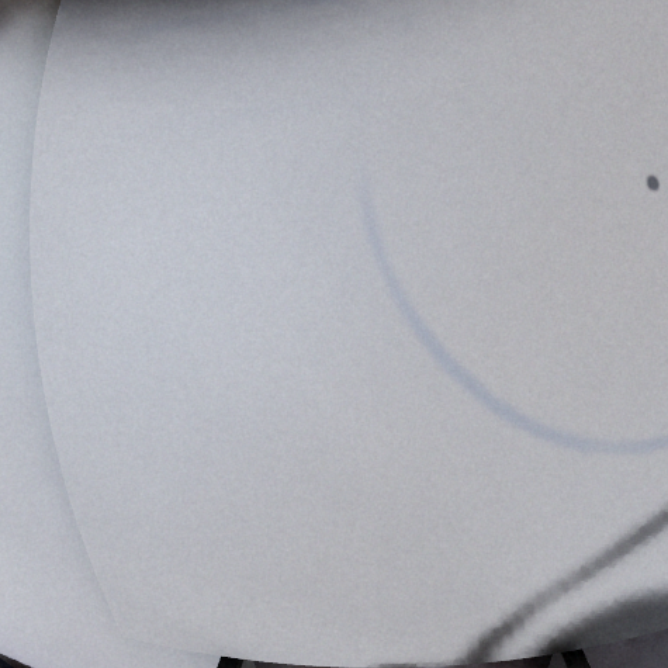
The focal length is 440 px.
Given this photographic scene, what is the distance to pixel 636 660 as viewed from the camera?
0.086m

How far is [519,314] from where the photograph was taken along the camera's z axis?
0.071 m

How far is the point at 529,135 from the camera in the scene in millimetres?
67

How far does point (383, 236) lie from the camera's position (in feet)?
0.238

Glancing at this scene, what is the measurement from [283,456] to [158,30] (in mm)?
92

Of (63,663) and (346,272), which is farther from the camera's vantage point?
(63,663)

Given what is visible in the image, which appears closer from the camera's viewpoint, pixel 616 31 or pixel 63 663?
pixel 616 31

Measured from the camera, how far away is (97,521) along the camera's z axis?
0.291 feet

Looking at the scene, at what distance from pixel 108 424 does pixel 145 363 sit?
0.057 feet

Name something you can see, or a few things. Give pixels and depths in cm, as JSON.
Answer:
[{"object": "board", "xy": [454, 132], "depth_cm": 6.8}]

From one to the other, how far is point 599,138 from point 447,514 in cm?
7.9

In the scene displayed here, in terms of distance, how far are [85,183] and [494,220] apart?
3.16 inches

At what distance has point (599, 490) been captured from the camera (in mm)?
74

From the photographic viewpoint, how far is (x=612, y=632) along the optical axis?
3.07 inches

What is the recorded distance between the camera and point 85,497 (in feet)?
0.289

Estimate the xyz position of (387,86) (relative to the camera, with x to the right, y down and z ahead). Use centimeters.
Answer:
(0.8, -4.4, 6.9)

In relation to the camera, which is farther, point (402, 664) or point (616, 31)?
point (402, 664)

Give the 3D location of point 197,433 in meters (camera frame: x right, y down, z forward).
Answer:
(-0.027, 0.019, 0.082)
